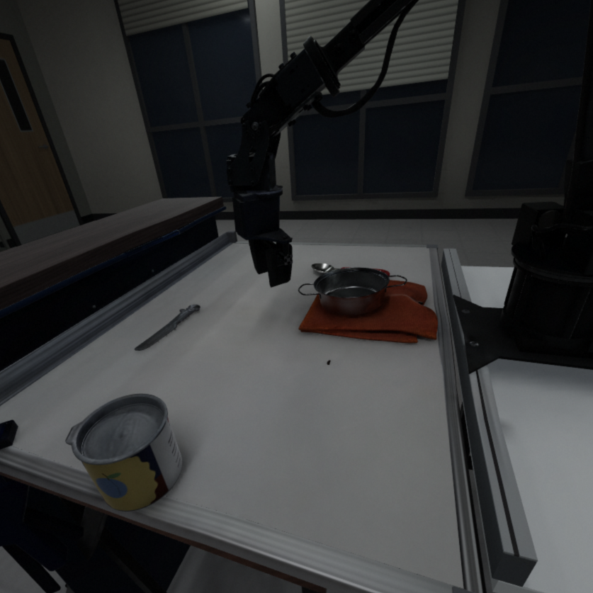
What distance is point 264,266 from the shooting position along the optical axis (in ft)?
1.445

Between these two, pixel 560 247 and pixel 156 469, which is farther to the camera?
pixel 560 247

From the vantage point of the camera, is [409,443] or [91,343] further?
[91,343]

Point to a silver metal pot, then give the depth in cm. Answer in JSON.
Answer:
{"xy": [339, 295], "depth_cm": 49.5}

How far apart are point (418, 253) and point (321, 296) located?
299 millimetres

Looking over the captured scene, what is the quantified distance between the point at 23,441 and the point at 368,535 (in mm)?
311

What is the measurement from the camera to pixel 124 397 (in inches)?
9.97

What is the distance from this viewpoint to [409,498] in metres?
0.227

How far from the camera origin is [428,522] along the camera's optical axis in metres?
0.212

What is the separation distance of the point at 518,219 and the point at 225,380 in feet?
1.231

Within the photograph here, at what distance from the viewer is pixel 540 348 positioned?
0.360 m

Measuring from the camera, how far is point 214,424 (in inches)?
11.65

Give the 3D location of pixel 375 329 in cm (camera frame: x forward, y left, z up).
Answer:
(41.2, -9.5, -4.3)

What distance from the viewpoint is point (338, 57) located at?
30.6 centimetres

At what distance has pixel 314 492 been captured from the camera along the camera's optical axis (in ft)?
0.767

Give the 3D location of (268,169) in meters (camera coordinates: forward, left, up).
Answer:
(0.352, 0.031, 0.126)

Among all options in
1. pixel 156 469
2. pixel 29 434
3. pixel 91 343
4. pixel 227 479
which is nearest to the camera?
pixel 156 469

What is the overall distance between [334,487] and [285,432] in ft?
0.212
